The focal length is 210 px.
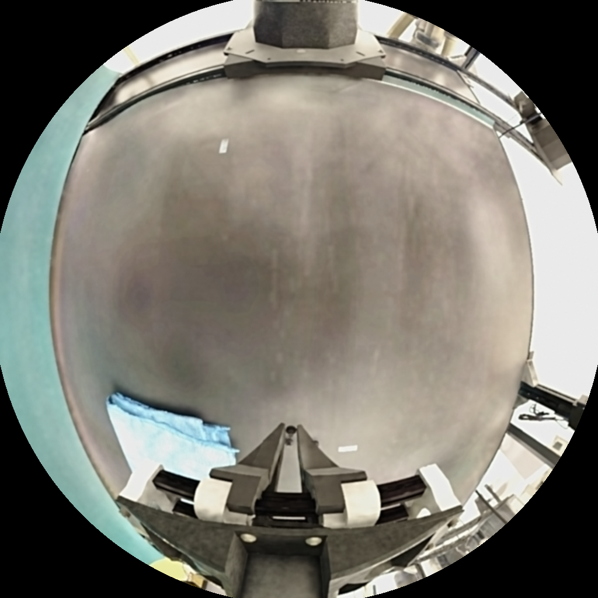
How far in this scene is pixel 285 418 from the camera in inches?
6.46

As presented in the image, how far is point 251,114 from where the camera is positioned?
15.6 centimetres

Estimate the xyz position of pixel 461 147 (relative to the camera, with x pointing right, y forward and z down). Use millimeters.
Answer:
(200, 157, -187)

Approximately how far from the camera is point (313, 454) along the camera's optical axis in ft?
0.328

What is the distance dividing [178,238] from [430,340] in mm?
242

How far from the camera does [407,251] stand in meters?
0.160

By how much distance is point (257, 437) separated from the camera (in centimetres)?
16.5

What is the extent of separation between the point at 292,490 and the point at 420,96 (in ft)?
1.697

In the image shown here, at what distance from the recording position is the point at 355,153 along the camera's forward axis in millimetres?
158

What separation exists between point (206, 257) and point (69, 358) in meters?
0.281

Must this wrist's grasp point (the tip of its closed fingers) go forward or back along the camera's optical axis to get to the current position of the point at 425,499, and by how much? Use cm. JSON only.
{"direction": "back", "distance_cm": 8.9}

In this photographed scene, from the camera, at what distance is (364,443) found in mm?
165

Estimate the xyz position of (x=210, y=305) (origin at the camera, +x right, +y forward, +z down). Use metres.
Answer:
(-0.072, 0.162, 0.005)

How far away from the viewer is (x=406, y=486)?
0.063 metres

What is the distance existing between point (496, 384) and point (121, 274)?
1.456 ft

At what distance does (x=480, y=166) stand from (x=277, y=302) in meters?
0.301

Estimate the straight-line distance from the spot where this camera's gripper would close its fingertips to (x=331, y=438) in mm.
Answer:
51

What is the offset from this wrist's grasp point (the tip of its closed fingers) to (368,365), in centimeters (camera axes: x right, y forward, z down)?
(6.4, 2.0, -4.6)

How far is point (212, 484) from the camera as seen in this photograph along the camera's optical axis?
0.197 ft

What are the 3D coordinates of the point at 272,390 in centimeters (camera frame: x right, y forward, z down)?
(-2.2, 16.4, 7.7)

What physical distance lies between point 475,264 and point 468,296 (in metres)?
0.036

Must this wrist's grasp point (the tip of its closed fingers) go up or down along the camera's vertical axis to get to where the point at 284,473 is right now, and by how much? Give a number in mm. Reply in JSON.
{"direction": "down", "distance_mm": 79}
